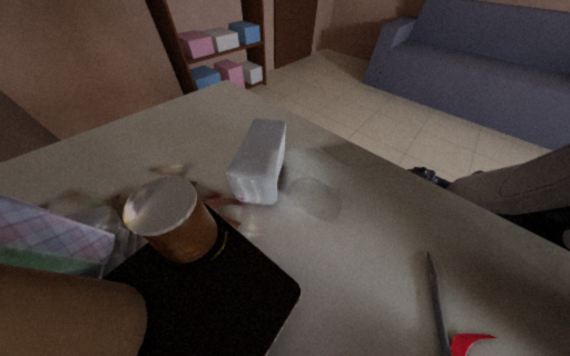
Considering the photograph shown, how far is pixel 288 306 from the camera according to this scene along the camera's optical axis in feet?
0.43

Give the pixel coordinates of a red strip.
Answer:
[463,343]

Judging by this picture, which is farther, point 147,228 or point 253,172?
point 253,172

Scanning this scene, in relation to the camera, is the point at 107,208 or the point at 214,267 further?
the point at 107,208

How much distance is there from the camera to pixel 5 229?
0.11m

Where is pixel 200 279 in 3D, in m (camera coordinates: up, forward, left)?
(-0.081, 0.141, 0.067)

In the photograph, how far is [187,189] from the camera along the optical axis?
12.3cm

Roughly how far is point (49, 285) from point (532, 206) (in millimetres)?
645

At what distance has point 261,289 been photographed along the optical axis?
0.454 ft

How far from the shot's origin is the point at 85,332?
0.08 metres

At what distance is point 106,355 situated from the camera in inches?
3.59

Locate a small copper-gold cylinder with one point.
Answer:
[165,219]

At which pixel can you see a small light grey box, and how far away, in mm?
(247, 174), 225 mm

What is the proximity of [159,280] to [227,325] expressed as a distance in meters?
0.06

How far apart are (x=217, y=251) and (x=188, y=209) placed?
0.193 ft

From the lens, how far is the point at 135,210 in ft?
0.36

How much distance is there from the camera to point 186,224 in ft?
0.38

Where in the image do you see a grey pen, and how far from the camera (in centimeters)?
[436, 308], 19.3 centimeters

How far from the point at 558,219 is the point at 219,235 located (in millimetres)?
579

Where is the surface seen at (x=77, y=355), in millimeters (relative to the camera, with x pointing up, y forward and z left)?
(-78, 78, 91)
